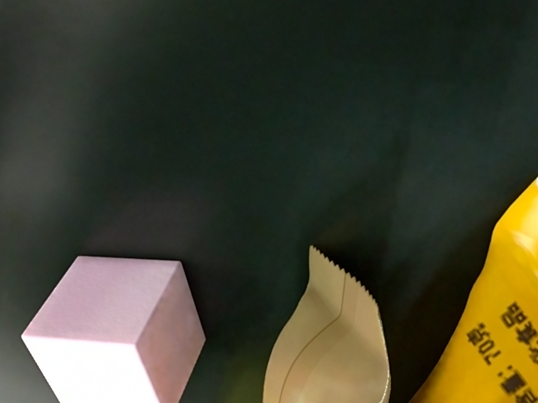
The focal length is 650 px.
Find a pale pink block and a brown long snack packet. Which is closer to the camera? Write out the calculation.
Pale pink block: pixel (131, 310), depth ~ 17.8 cm
Brown long snack packet: pixel (349, 363), depth ~ 15.0 cm
Comparison: 15.0 < 17.8
Closer to the camera: brown long snack packet
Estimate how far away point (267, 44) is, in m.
0.142
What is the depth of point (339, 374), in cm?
15.0
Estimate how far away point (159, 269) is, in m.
0.190
